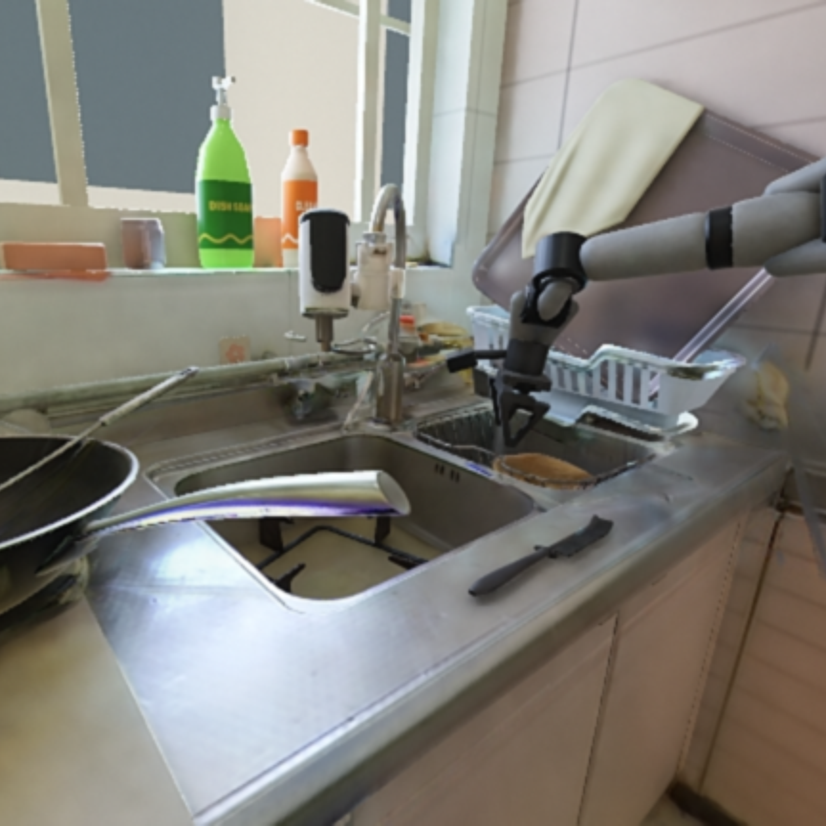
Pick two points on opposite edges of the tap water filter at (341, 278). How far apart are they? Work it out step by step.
Real span ≈ 12.9 cm
Edge pixels: (300, 280), (405, 277)
Apparent span = sqrt((405 - 300)^2 + (280 - 277)^2) = 105 px
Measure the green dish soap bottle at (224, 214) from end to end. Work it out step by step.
Real span ≈ 21.6 cm
Edge pixels: (219, 118), (228, 269)
Apparent span = sqrt((228 - 219)^2 + (269 - 118)^2) = 151 px
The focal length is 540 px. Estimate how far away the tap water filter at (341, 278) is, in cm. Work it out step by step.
Distance from the camera = focal length * real span / apparent span = 540 * 12.9 / 105 = 66.3 cm
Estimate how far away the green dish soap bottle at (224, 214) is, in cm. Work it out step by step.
Distance from the camera = focal length * real span / apparent span = 540 * 21.6 / 151 = 77.2 cm
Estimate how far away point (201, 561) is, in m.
0.501
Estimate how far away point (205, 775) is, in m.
0.298
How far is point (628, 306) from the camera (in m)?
0.865
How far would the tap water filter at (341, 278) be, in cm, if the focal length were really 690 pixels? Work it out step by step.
Distance from the camera = focal length * real span / apparent span = 690 * 12.9 / 105 = 84.8 cm
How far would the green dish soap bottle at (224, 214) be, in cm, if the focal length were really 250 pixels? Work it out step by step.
Distance from the camera = focal length * real span / apparent span = 250 * 21.6 / 151 = 35.8 cm
